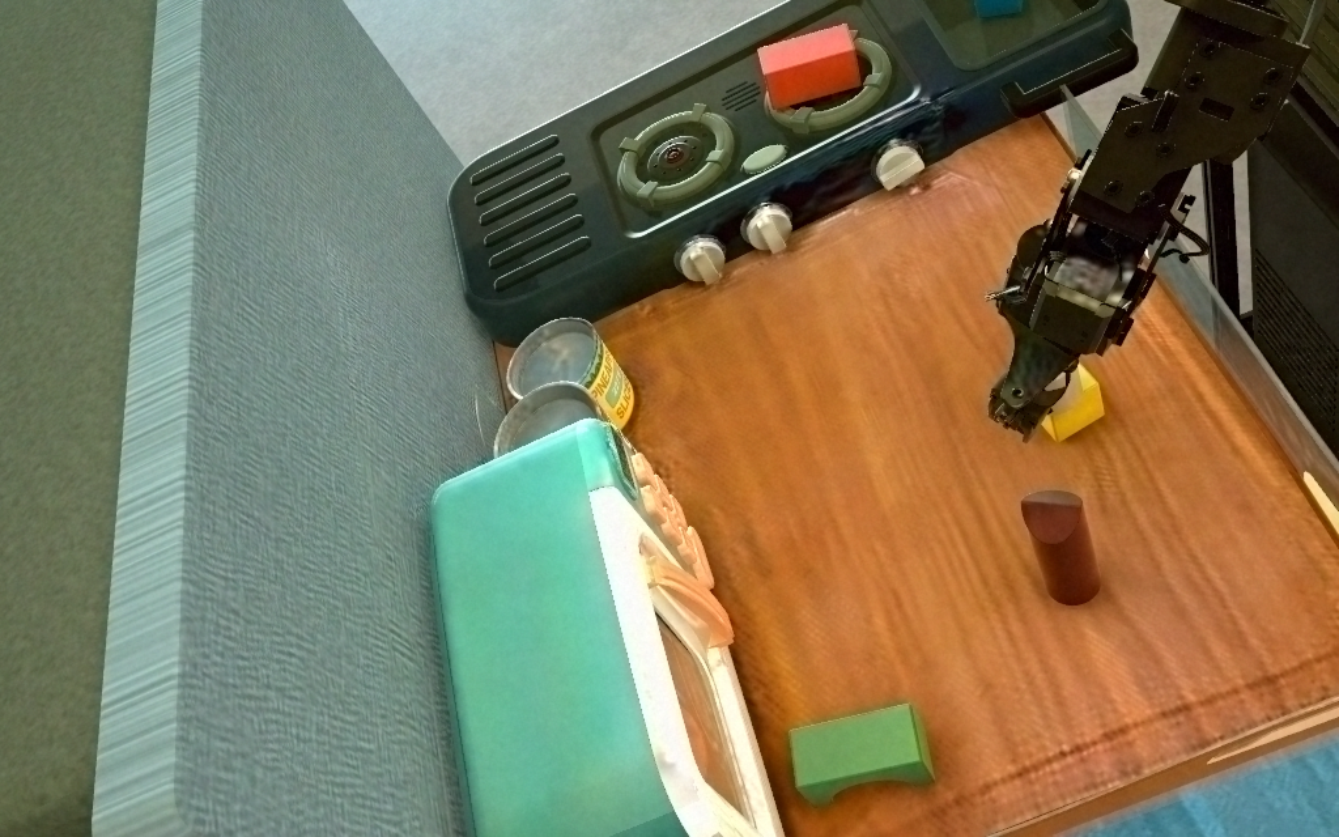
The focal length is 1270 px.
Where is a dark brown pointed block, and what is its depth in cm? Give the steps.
Position in the image: (1062, 523)
Edges: (1034, 554), (1091, 540)
Span in the image = sqrt((1091 - 1034)^2 + (554 - 540)^2) = 59 px
True span ≈ 2.7 cm
Distance from the camera = focal length * true span / span in the image = 1270 * 2.7 / 59 = 58.1 cm
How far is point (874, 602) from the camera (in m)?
0.670
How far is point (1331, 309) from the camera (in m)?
1.028
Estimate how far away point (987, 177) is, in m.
0.807
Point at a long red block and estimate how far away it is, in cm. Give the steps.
Position in the image: (828, 59)
Edges: (765, 79), (856, 53)
Span in the image = sqrt((856 - 765)^2 + (79 - 53)^2) = 95 px
True span ≈ 6.0 cm
Distance from the camera = focal length * true span / span in the image = 1270 * 6.0 / 95 = 80.2 cm
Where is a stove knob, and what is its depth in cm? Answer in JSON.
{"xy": [897, 171], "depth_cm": 80.9}
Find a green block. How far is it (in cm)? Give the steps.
Position in the image: (842, 767)
Edges: (794, 769), (926, 742)
Span in the image = sqrt((926 - 794)^2 + (769 - 742)^2) = 135 px
True span ≈ 6.4 cm
Distance from the camera = focal length * true span / span in the image = 1270 * 6.4 / 135 = 60.2 cm
